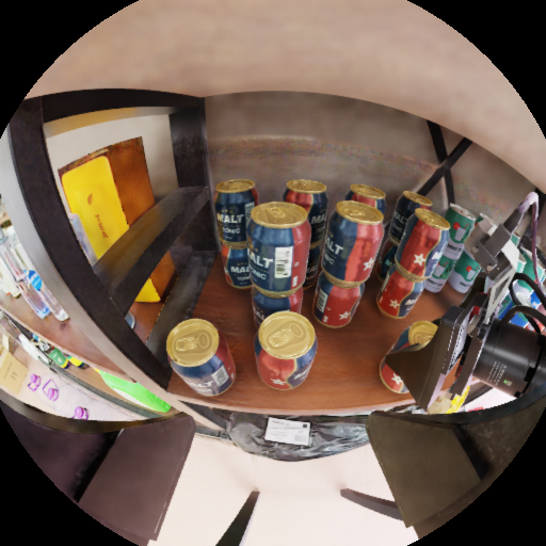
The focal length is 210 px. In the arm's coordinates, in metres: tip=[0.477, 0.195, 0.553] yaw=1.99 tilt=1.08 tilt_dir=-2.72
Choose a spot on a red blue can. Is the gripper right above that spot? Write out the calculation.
Red blue can: pixel (286, 347)
Where the gripper would land: (273, 448)
Error right in the picture ≈ 0.009 m
Error up in the picture ≈ 0.079 m
Picture right, in the arm's axes = (cos(yaw), sin(yaw)) = (cos(1.99), sin(1.99)) = (-0.407, 0.913)
Picture up, in the arm's axes = (-sin(yaw), cos(yaw)) = (-0.913, -0.407)
Move = error right * picture right + error up * picture up = 0.009 * (-0.407, 0.913) + 0.079 * (-0.913, -0.407) = (-0.076, -0.024) m
New position = tip + move = (0.477, 0.195) + (-0.076, -0.024) = (0.401, 0.171) m
Length of the move = sqrt((-0.076)^2 + (-0.024)^2) = 0.080 m
Lined up (within 0.02 m)? 0.080 >= 0.02, so no
